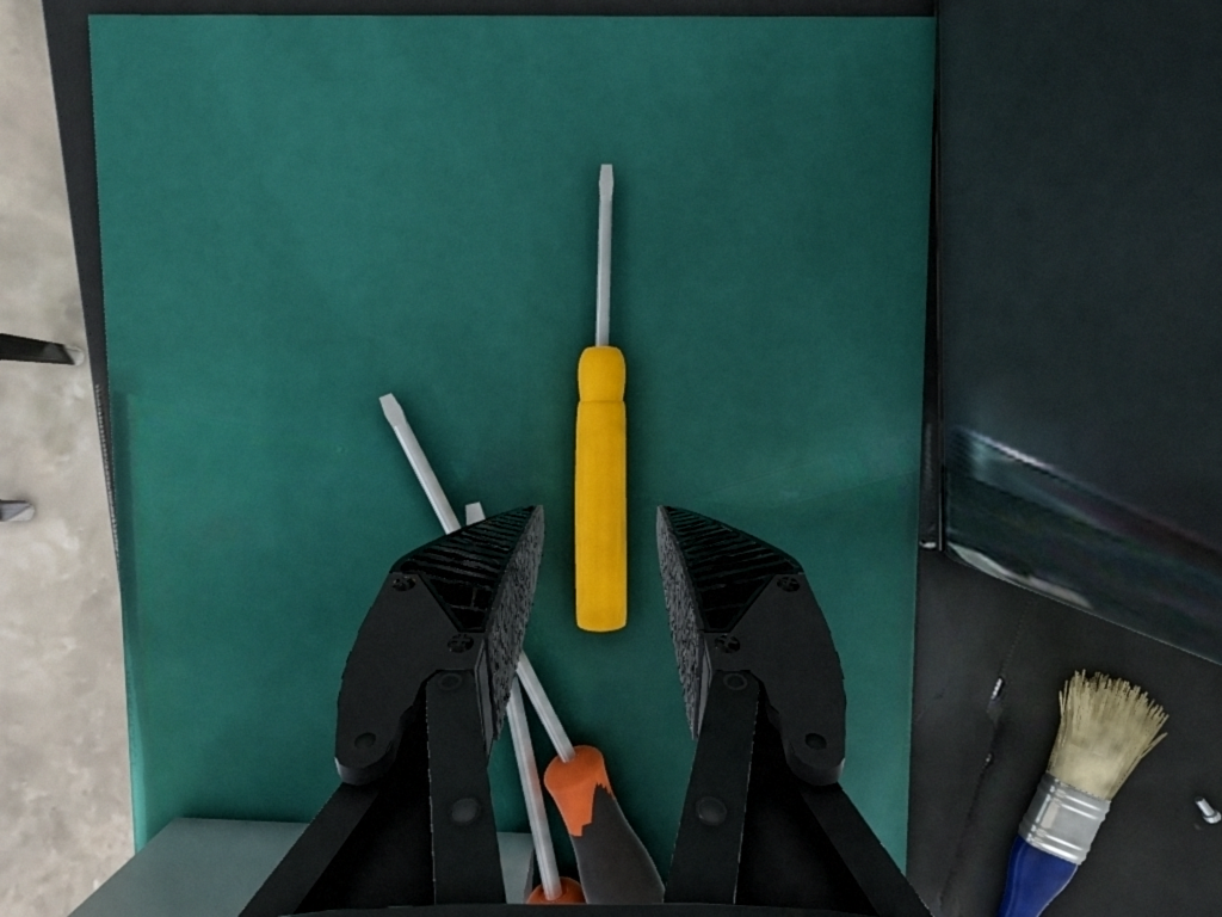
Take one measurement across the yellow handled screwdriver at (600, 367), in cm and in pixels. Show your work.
Physical size ≈ 16.7 cm
Opposite edges: (600, 171), (600, 631)
Size in the image = 631 - 171 = 460 px
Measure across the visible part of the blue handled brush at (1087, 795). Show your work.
Physical size ≈ 8.7 cm
Opposite edges: (1057, 895), (1122, 681)
Size in the image = √((1122 - 1057)² + (895 - 681)²) = 224 px
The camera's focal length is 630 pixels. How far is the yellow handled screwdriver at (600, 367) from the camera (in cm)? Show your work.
Distance from the camera = focal length · physical size / size in the image = 630 · 16.7 / 460 = 22.9 cm
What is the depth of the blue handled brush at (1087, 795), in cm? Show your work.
Distance from the camera = focal length · physical size / size in the image = 630 · 8.7 / 224 = 24.5 cm
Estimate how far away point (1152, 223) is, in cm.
14.6
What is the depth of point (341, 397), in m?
0.241
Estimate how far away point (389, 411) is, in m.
0.231
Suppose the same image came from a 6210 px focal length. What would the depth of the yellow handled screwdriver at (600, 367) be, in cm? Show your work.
Distance from the camera = focal length · physical size / size in the image = 6210 · 16.7 / 460 = 225.4 cm
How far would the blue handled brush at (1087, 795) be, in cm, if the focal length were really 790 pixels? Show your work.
Distance from the camera = focal length · physical size / size in the image = 790 · 8.7 / 224 = 30.7 cm
